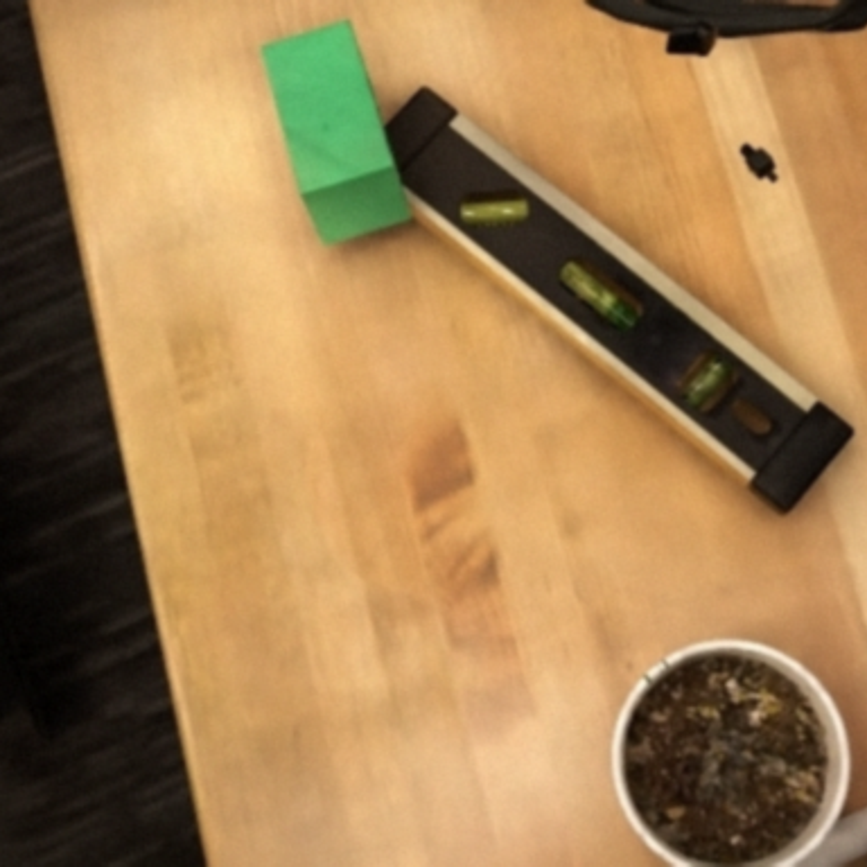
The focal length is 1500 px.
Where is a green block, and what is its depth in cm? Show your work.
Location: (355, 163)
Edge pixels: (303, 34), (364, 232)
Size in pixels = sqrt((364 - 303)**2 + (232 - 34)**2) = 207 px
Actual size ~ 8.2 cm
Depth = focal length * actual size / size in pixels = 1500 * 8.2 / 207 = 59.4 cm
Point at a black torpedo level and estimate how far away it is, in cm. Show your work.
Location: (540, 220)
Edge pixels: (388, 122), (819, 473)
Size in pixels = sqrt((819 - 388)**2 + (473 - 122)**2) = 556 px
Actual size ~ 22.1 cm
Depth = focal length * actual size / size in pixels = 1500 * 22.1 / 556 = 59.6 cm
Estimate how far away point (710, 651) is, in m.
0.521
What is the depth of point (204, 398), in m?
0.598
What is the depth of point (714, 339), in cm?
58.6
